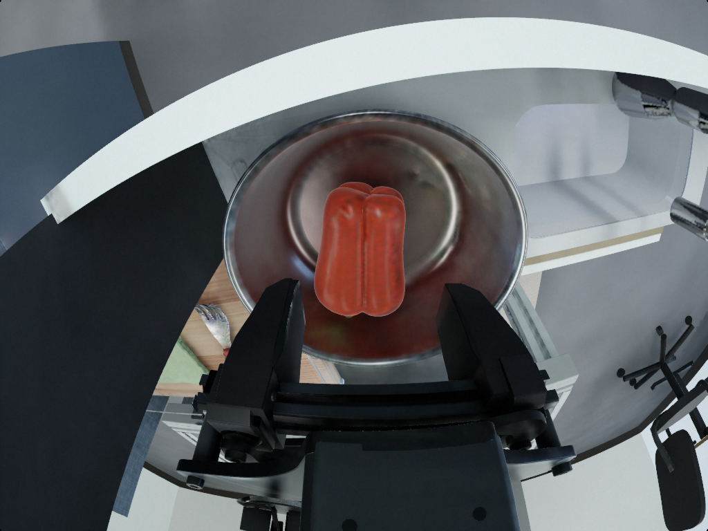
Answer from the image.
Prompt: Tell me the distance from the viewpoint to the fork @ x=215, y=327. Answer in a sentence.
Response: It's about 23.0cm away.

Prompt: Give the range difference of the red bell pepper @ x=361, y=258 relative to the spot at x=493, y=404. Tell me briefly.
Response: 5.6cm farther.

Prompt: How far off is the spot at x=350, y=17 from whoever took this picture? Answer in a sentence.
Response: Its depth is about 47.1cm.

Prompt: What's the z-distance of the spot at x=297, y=419 from the camera? Answer in a sentence.
Response: The spot at x=297, y=419 sits about 6.8cm away.

Prompt: Nearer to camera: the spot at x=367, y=163, or the spot at x=272, y=327? Answer in a sentence.
Response: Pretty sure it's the spot at x=272, y=327.

Prompt: Which is closer to where the photo was taken from, the spot at x=225, y=375 or the spot at x=187, y=189? Tell me briefly.
Response: The spot at x=225, y=375.

Prompt: The red bell pepper @ x=361, y=258 to the fork @ x=215, y=327, how far? Tell me briefly.
Response: Somewhere around 16.8cm.

